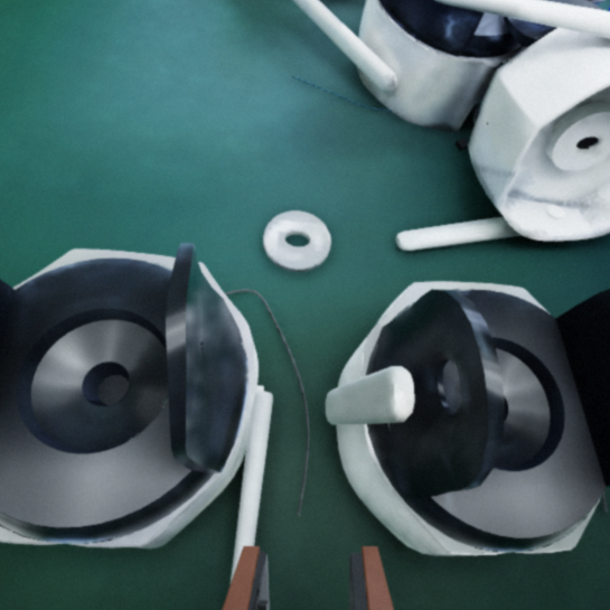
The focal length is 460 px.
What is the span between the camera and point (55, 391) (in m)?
0.188

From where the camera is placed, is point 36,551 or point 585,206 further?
point 585,206

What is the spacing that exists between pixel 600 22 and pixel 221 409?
0.251m

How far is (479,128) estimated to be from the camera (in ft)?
0.929

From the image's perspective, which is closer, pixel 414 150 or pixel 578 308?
pixel 578 308

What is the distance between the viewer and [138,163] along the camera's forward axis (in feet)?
1.004

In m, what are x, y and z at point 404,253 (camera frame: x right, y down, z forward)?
(0.066, -0.034, 0.301)

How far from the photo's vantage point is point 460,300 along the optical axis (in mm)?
144

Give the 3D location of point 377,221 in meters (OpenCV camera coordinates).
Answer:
(0.050, -0.057, 0.308)

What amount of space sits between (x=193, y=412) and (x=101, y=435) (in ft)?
0.202

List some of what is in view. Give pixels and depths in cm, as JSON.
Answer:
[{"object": "white ring", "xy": [293, 257], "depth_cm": 28.6}]

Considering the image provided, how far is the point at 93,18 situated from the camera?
0.353m

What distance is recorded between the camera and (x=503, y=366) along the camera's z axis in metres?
0.210

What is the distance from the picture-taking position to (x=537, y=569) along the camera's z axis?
0.778ft

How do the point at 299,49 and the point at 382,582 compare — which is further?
the point at 299,49

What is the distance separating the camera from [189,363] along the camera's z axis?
0.132 metres

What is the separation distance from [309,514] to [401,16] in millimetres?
306

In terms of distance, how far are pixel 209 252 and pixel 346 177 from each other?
0.109 meters
